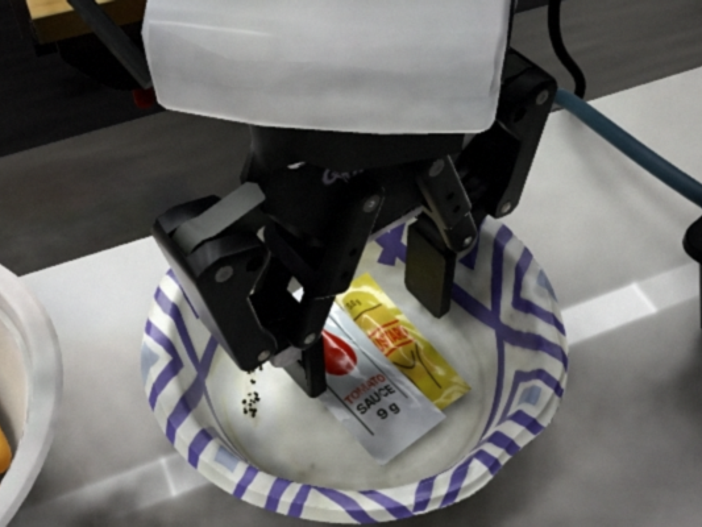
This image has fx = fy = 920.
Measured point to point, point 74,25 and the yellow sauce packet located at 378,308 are 48.6 cm apart.
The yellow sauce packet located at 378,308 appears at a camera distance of 37.3 cm.
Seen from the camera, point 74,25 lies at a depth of 74.3 cm.
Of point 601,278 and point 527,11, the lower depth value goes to point 601,278.
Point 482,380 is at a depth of 35.2 cm.
